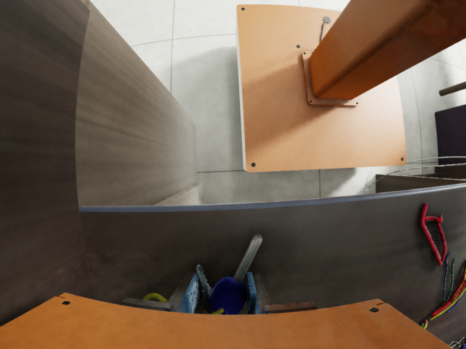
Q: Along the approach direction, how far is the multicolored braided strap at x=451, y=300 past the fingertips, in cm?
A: 1.4 cm
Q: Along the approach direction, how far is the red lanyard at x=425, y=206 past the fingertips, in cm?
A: 0.6 cm
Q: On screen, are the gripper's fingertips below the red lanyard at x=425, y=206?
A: yes
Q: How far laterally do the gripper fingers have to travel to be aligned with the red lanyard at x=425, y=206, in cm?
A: right: 19.8 cm
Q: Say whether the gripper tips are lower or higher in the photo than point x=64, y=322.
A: higher
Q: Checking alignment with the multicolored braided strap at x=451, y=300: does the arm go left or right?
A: right
